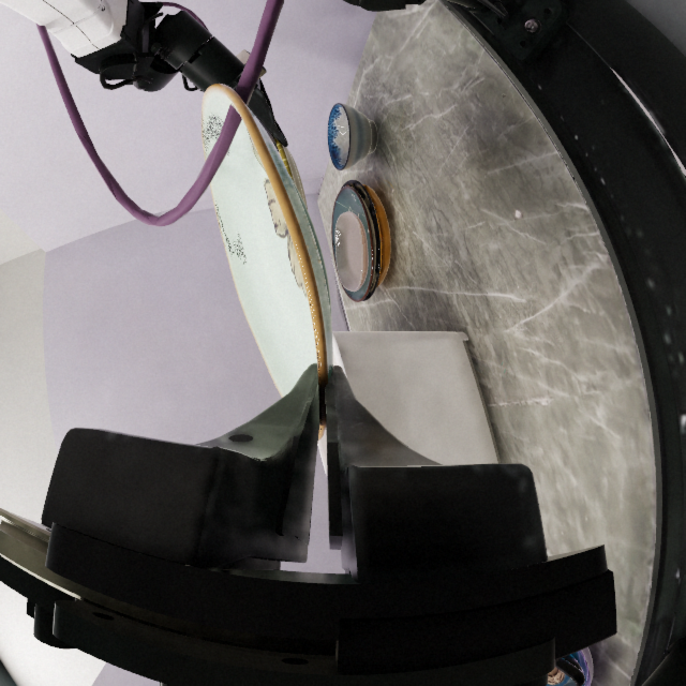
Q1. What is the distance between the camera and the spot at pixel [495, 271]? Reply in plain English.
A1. In camera coordinates, the spot at pixel [495, 271] has a depth of 329 millimetres.

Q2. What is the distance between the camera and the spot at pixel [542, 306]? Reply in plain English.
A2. In camera coordinates, the spot at pixel [542, 306] has a depth of 275 millimetres.

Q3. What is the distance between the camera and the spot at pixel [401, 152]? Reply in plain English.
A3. In camera coordinates, the spot at pixel [401, 152] has a depth of 445 millimetres.

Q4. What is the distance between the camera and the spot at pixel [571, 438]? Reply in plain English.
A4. In camera coordinates, the spot at pixel [571, 438] has a depth of 260 millimetres.

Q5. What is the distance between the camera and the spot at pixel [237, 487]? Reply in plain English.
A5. In camera coordinates, the spot at pixel [237, 487] has a depth of 36 millimetres.

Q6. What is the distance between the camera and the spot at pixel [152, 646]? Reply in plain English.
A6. In camera coordinates, the spot at pixel [152, 646] has a depth of 17 millimetres.

